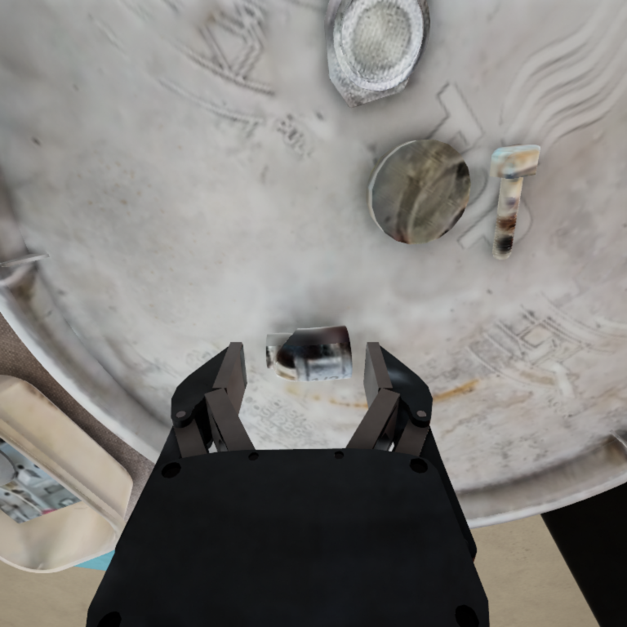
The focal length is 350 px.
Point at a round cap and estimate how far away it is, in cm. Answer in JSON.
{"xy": [423, 211], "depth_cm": 15.4}
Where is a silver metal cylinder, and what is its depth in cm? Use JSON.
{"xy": [318, 352], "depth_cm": 18.1}
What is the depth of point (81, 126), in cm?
15.2
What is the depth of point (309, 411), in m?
0.237
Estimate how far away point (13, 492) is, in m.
0.253
